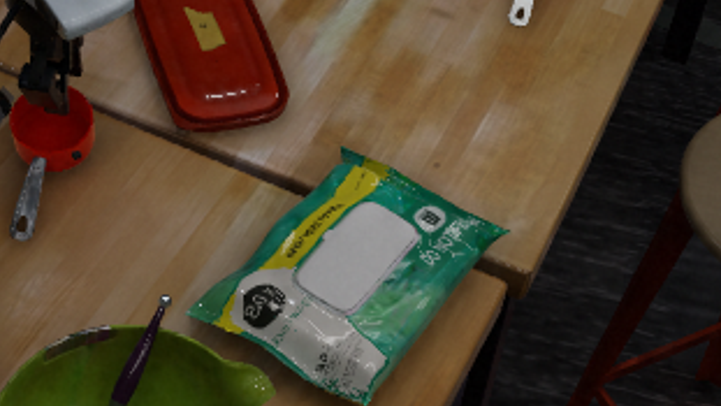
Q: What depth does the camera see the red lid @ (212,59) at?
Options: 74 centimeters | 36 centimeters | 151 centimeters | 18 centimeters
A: 151 centimeters
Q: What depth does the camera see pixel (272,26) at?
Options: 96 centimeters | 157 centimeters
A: 157 centimeters
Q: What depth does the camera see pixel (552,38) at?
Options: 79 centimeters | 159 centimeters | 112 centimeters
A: 159 centimeters
